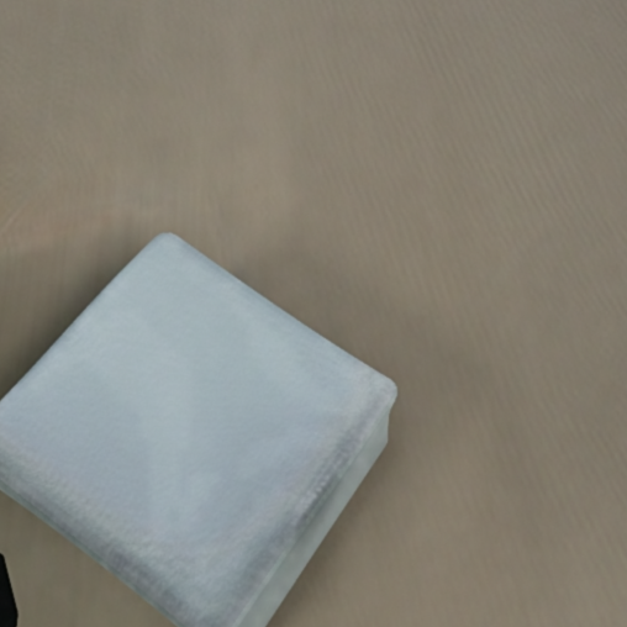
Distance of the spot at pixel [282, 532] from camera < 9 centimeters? no
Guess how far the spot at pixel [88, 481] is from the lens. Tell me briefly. Depth: 19.9 centimeters.
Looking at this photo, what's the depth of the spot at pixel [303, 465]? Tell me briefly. The spot at pixel [303, 465] sits about 19.3 centimeters away.
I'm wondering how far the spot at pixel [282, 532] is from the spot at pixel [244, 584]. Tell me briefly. Estimated: 1.6 centimeters.
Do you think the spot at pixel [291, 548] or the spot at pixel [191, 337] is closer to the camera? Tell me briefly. The spot at pixel [291, 548] is closer.
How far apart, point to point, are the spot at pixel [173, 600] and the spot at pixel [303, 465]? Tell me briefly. Somewhere around 4.9 centimeters.
